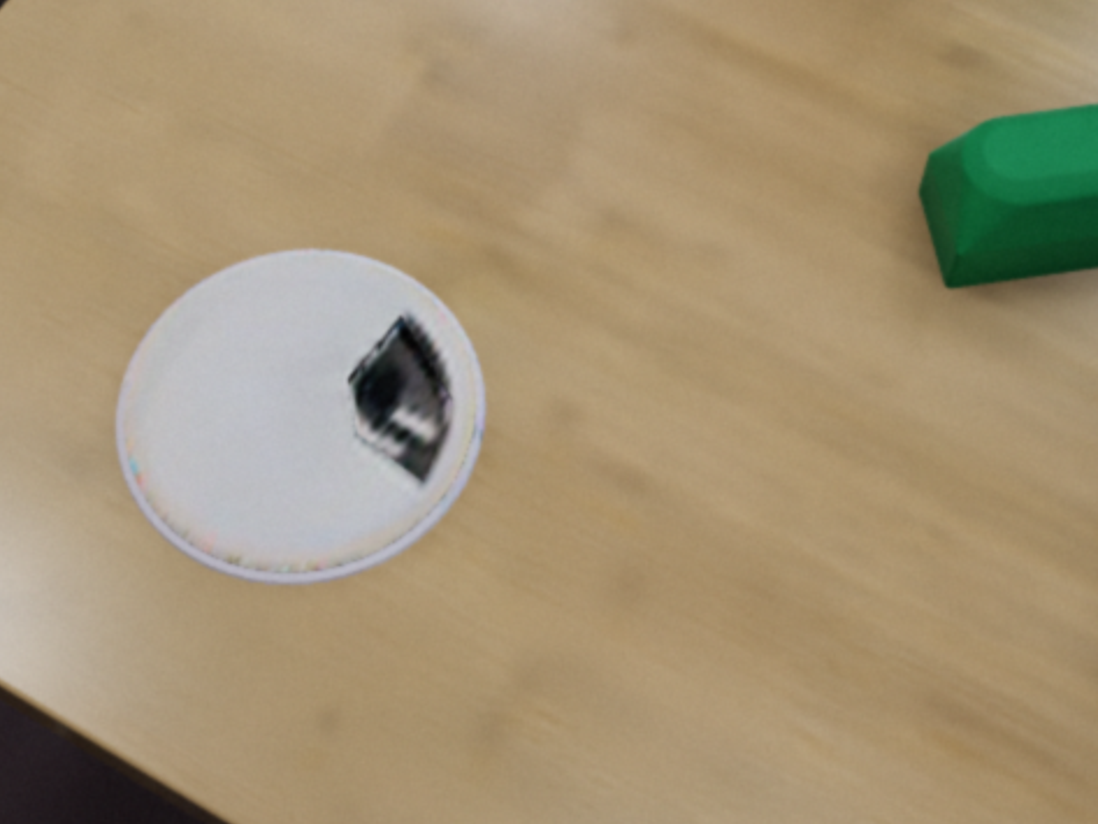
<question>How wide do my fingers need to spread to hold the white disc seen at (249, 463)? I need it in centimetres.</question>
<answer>8.9 cm</answer>
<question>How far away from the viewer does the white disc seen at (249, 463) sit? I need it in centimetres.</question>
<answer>52.4 cm</answer>
